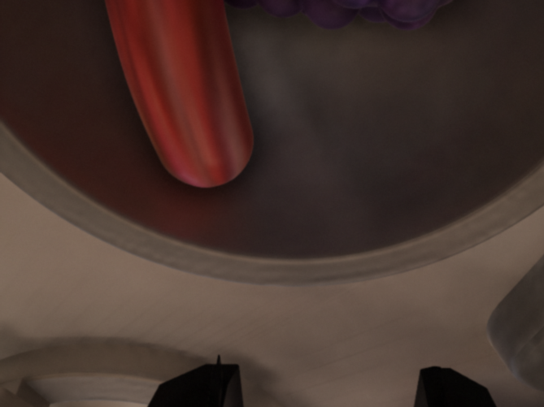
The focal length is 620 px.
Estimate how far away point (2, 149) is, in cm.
14.1
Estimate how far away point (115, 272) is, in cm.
16.8
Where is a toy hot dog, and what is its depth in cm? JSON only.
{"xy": [198, 98], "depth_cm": 14.2}
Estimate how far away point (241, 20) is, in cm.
18.1
